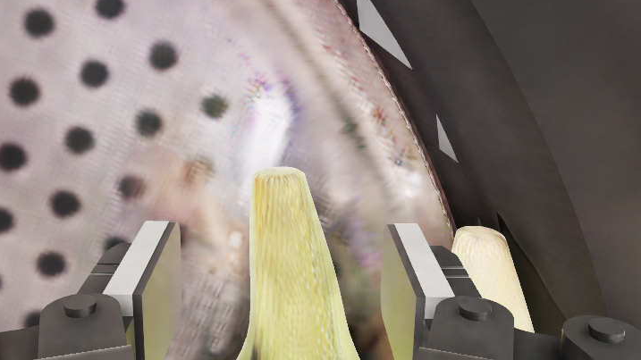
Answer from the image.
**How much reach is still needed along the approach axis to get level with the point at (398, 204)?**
approx. 3 centimeters

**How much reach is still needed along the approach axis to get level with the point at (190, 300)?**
approx. 3 centimeters

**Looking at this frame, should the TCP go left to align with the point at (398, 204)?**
nope

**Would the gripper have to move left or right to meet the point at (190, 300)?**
left

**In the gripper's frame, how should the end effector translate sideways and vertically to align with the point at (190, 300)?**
left by 2 centimeters; down by 2 centimeters

